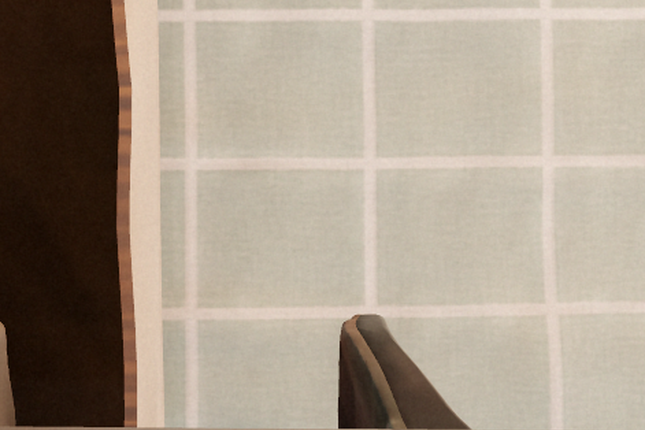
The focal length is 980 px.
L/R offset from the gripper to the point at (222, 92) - right: 0.6 cm
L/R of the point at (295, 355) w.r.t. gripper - right
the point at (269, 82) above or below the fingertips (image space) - above
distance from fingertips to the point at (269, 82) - 12.3 cm
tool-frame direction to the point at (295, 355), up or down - down
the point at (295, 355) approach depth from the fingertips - 8.4 cm
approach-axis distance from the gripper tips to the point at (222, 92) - 12.0 cm
